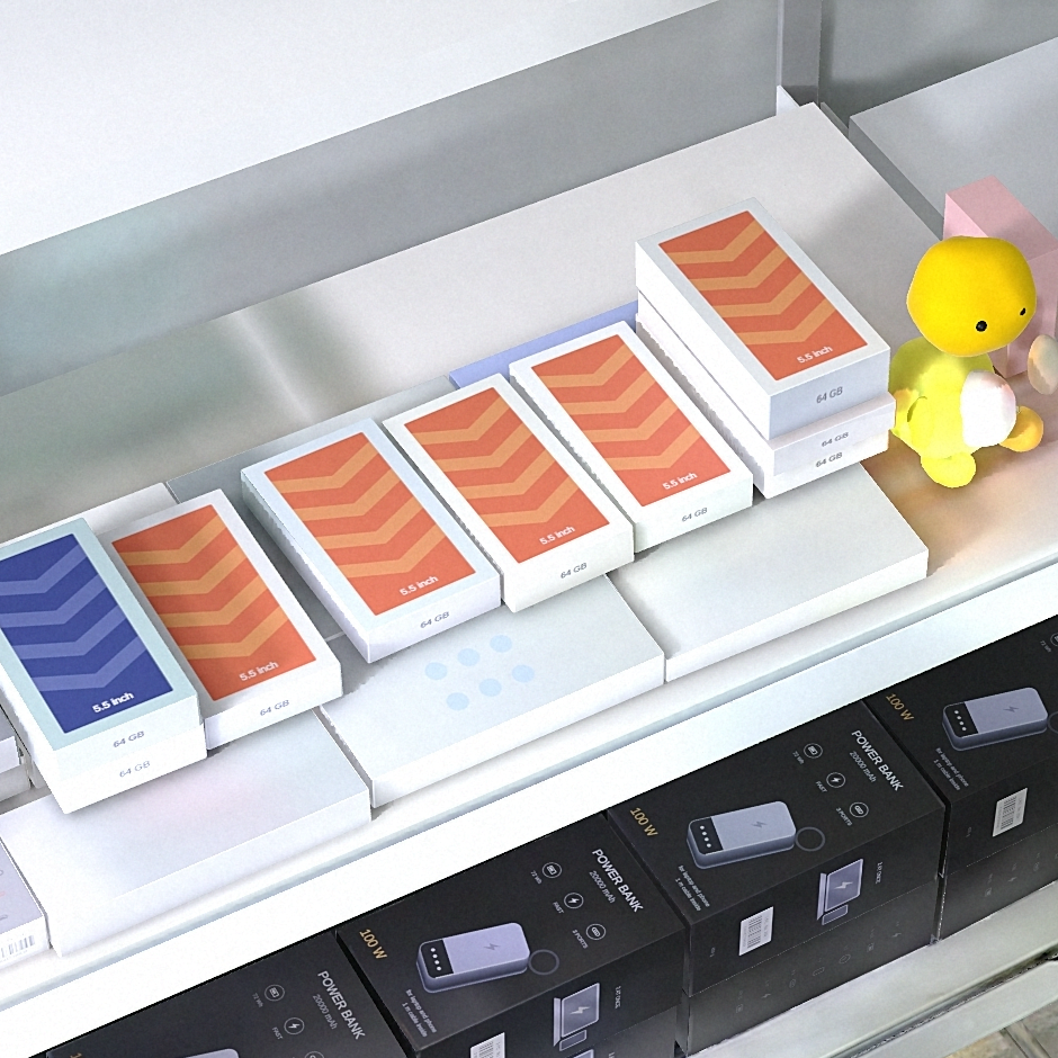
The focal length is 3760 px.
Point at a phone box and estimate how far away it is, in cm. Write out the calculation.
Pixel: (102, 701)
Edge pixels: (3, 691), (141, 607)
Span in the image = sqrt((141 - 3)^2 + (691 - 607)^2) = 162 px
Real span: about 8.5 cm
Distance from the camera = focal length * real span / span in the image = 3760 * 8.5 / 162 = 197.3 cm
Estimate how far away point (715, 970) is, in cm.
225.3
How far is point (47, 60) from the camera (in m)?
1.773
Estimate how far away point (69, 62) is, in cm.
177.1
